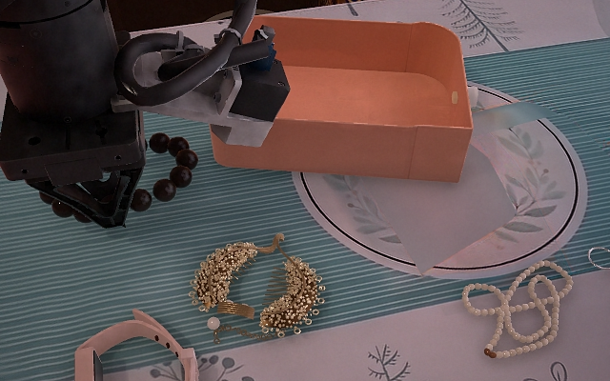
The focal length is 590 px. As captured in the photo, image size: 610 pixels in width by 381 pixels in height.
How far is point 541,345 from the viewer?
33.8cm

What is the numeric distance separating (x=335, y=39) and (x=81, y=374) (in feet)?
1.087

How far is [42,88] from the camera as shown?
27.5cm

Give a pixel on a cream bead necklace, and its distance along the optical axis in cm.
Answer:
(555,321), 34.8 cm

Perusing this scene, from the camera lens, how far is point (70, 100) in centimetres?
28.3

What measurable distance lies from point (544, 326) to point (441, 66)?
0.795 ft

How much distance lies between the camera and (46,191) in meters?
0.325

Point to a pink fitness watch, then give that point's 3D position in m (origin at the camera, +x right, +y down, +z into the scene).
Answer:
(87, 371), at (-0.112, 0.094, 0.306)

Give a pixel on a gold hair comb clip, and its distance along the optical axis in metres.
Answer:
(222, 268), 0.364 metres

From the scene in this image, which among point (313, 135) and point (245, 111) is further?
point (313, 135)

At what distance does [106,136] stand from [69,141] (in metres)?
0.018

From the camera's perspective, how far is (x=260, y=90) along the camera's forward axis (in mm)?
321

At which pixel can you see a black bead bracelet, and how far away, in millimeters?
[184, 166], 398 millimeters

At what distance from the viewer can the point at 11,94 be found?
11.32 inches

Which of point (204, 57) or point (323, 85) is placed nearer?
point (204, 57)

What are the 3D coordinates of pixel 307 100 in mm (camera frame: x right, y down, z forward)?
(2, -75, 495)

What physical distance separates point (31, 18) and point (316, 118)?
0.857ft

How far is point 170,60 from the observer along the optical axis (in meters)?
0.300

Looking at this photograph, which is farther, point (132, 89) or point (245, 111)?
point (245, 111)

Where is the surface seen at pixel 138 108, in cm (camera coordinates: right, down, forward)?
(-8.3, -4.1, 29.8)

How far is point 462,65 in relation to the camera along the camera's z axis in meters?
0.444
